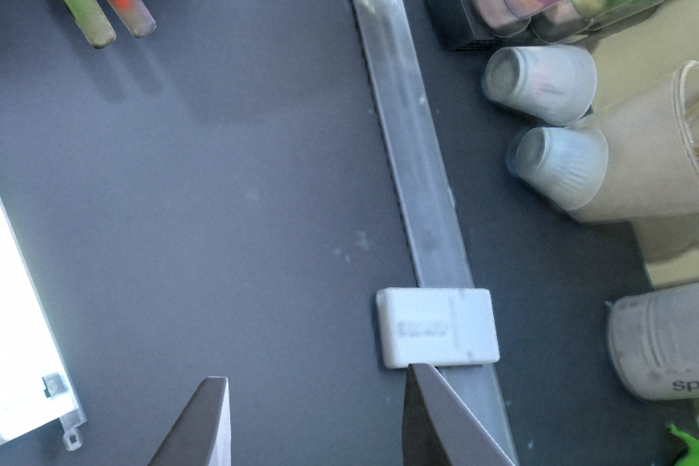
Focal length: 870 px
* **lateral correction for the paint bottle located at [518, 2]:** right
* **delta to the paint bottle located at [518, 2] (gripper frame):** right by 12.3cm, then down by 8.3cm, then forward by 37.6cm
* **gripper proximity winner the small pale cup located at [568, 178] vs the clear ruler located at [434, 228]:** the clear ruler
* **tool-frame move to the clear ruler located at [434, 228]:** right by 6.9cm, then down by 16.8cm, then forward by 27.8cm
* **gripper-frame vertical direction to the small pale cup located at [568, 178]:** down
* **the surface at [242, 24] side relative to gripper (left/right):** left
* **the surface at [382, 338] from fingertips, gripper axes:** right by 3.8cm, then down by 18.3cm, then forward by 21.3cm
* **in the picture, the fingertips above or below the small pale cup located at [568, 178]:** below
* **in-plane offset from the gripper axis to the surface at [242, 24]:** left by 2.6cm, then down by 6.1cm
